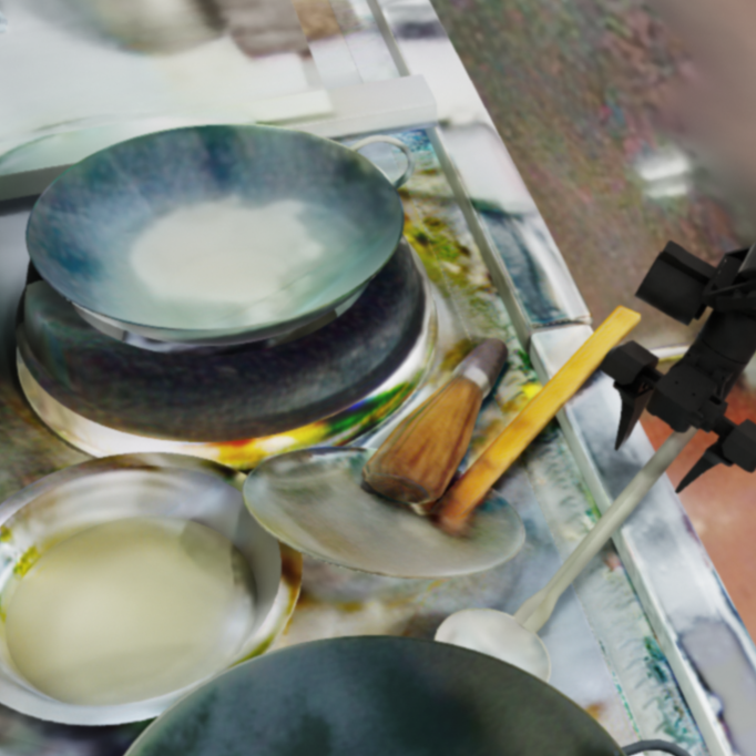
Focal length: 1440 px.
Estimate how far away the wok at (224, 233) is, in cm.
171.7
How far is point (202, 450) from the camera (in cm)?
162.1
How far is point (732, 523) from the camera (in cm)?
261.1
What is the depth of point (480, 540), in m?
1.49
